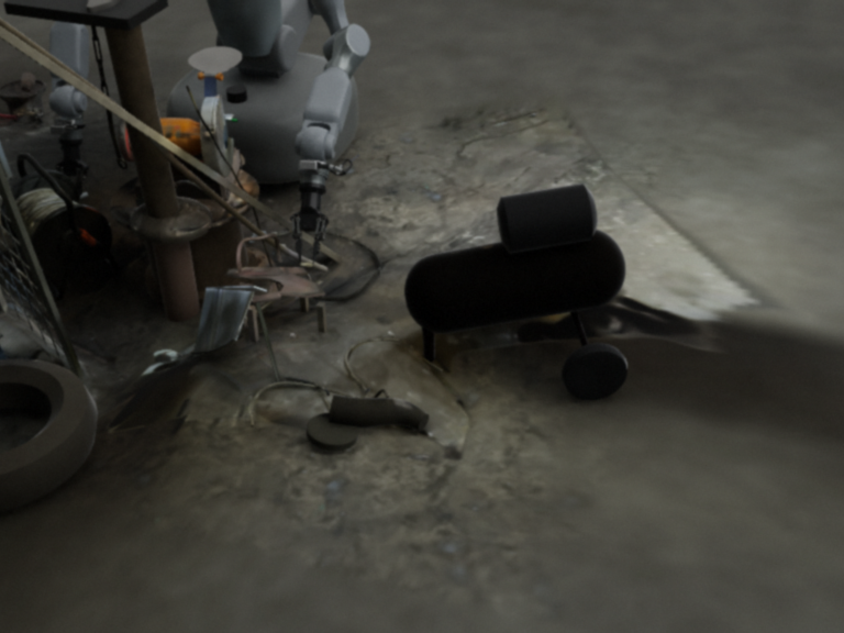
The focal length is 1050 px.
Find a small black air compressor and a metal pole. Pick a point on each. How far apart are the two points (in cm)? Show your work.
Small black air compressor: at (563, 251), depth ~ 228.7 cm
Metal pole: at (160, 201), depth ~ 253.1 cm
Difference across the image ~ 94.8 cm
Depth difference = 253.1 - 228.7 = 24.4 cm
Total distance = sqrt(difference across the image**2 + depth difference**2) = sqrt(94.8**2 + 24.4**2) = 97.9 cm
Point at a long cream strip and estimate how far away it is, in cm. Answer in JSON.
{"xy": [198, 165], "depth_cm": 247.7}
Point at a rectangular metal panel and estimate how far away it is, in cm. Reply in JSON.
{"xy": [219, 319], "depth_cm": 248.5}
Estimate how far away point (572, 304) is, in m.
2.315
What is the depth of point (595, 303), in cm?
232.7
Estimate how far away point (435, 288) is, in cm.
227.3
